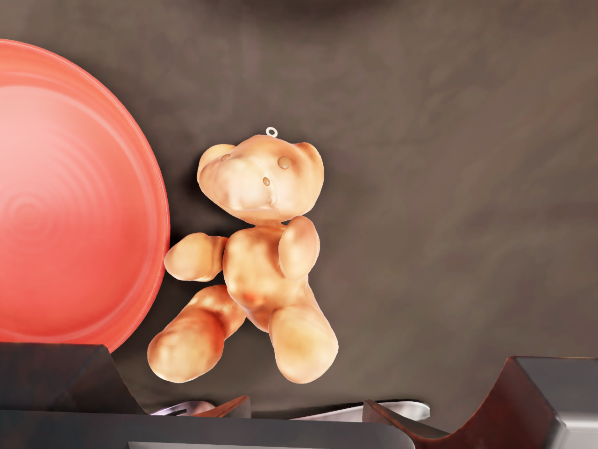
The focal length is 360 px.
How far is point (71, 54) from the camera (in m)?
0.203
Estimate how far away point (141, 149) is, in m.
0.200
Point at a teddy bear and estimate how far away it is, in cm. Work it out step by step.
Pixel: (261, 162)
Endpoints: (165, 254), (318, 255)
Span in pixels = √((318 - 165)² + (255 - 254)²) = 153 px
Real span ≈ 6.9 cm
Distance = focal length × real span / span in pixels = 360 × 6.9 / 153 = 16.2 cm
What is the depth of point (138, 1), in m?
0.197
